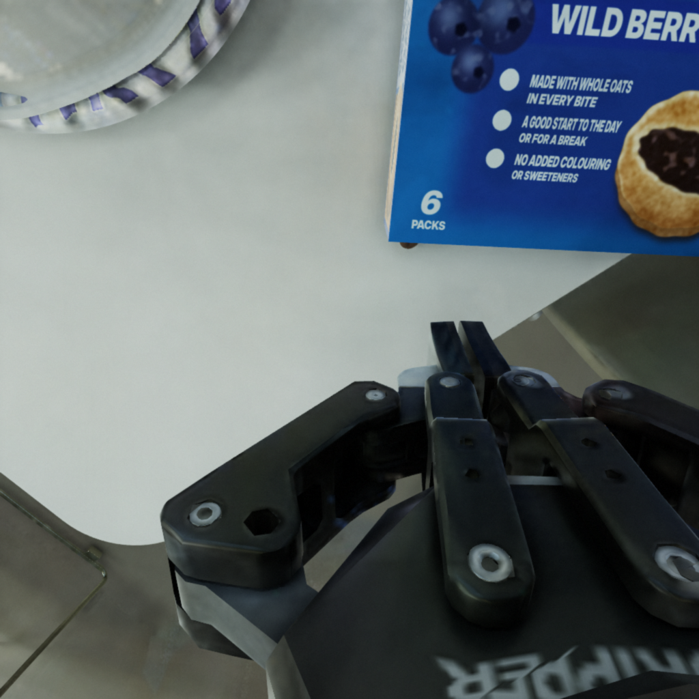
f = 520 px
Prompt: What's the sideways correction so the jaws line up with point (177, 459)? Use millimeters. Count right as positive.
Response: -118

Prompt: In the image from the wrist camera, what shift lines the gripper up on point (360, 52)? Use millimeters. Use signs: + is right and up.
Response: [-30, +88]

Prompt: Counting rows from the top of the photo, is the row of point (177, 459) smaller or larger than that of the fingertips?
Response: larger

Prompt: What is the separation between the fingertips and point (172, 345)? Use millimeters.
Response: 126

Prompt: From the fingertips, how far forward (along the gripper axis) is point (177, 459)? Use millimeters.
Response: 53

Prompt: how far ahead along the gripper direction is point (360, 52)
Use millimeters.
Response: 57

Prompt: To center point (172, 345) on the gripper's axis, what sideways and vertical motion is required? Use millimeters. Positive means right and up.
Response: [-111, -24]

